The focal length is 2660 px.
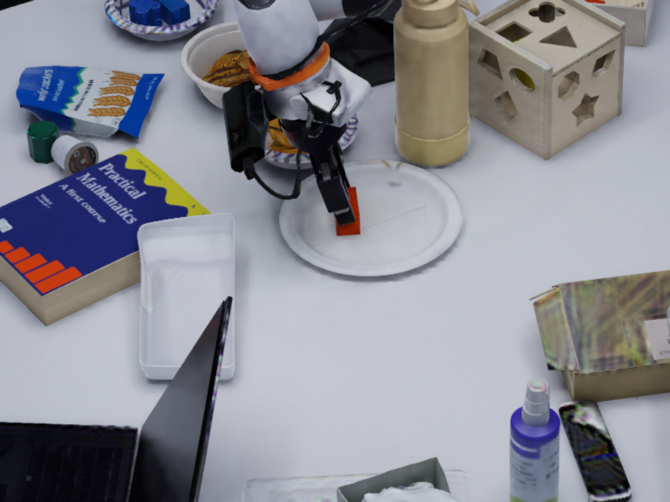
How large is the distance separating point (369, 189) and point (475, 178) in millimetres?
132

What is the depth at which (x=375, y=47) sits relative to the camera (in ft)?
11.40

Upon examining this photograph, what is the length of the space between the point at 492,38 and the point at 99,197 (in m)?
0.52

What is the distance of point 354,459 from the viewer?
292.3 cm

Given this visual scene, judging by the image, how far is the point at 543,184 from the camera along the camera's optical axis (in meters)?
3.28

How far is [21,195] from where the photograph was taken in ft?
10.84

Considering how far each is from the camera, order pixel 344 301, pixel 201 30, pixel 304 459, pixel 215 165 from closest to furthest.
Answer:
1. pixel 304 459
2. pixel 344 301
3. pixel 215 165
4. pixel 201 30

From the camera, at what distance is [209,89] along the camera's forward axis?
3384 mm

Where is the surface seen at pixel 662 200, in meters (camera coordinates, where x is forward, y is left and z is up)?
(3.250, -0.400, 0.062)

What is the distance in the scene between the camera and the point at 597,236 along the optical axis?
10.503 feet

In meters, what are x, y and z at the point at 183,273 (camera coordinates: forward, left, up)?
(3.119, 0.177, -0.026)

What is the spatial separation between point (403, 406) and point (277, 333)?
0.19 m

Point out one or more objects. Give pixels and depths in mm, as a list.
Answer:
- black phone (595, 469): 2885 mm
- cardboard box (612, 321): 2982 mm
- tan water bottle (434, 120): 3267 mm

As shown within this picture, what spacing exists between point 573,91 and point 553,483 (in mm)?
668

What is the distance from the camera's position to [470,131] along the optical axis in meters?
3.37

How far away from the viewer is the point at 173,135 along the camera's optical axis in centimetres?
338.6

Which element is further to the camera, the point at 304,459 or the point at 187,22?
the point at 187,22

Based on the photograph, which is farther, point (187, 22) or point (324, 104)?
point (187, 22)
